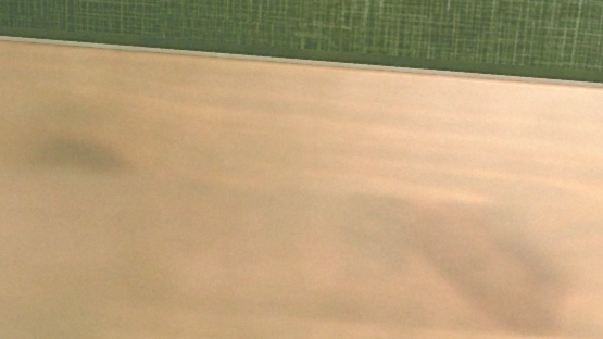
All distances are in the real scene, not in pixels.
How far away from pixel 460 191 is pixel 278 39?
769 millimetres

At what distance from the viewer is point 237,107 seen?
244 mm

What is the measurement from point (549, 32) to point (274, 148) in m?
0.79

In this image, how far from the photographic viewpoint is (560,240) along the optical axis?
24.4 cm

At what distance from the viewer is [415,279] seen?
0.25m

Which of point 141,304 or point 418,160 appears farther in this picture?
point 141,304

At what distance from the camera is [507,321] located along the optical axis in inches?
9.97

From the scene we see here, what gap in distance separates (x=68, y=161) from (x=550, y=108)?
0.15 m

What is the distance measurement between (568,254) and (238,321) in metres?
0.11

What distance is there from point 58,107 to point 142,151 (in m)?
0.03

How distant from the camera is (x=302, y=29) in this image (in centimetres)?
98.1

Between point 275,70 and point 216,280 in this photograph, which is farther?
point 216,280

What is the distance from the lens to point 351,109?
0.24 meters

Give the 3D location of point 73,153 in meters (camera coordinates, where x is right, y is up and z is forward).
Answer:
(-0.072, 0.005, 0.254)

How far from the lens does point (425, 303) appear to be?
10.03 inches

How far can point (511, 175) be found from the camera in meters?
0.24

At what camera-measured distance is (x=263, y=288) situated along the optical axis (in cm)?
25.9

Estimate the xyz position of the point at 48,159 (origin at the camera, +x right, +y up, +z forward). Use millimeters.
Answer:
(-80, 4, 255)

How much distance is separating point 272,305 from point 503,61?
77.3 centimetres

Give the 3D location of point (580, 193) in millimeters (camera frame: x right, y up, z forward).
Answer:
(90, -8, 239)
